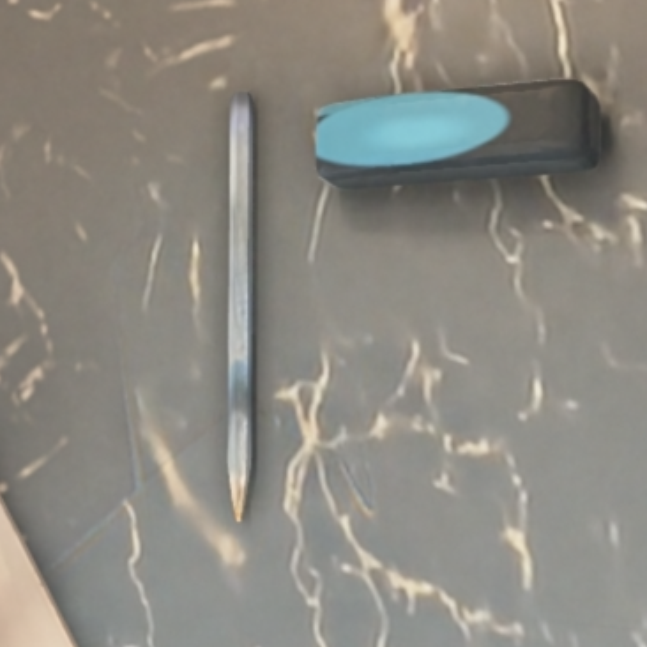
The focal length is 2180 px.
Query: Work out how far the grey pen near x=243, y=405 is from the camera's viewpoint.
Result: Roughly 70.7 cm
Query: I'd like the distance from the camera to the spot at pixel x=467, y=168.
Result: Roughly 68.0 cm
Query: What's the distance from my viewpoint to the spot at pixel x=566, y=112?
Result: Roughly 66.4 cm
Query: What's the length of the vector from the spot at pixel x=448, y=133 to the grey pen near x=243, y=405?
Result: Roughly 11.2 cm
Query: Please report the distance between the lens and the spot at pixel x=448, y=133.
Result: Roughly 67.7 cm
Query: Estimate, in the real 3D scene, the distance from the spot at pixel x=15, y=596 to the spot at pixel x=384, y=156.
Result: Roughly 19.2 cm
Query: How far off is the spot at pixel x=15, y=596 from whoever took this picture?
Result: Roughly 72.7 cm
Query: Depth reading at the spot at pixel x=384, y=156?
Result: Roughly 68.5 cm
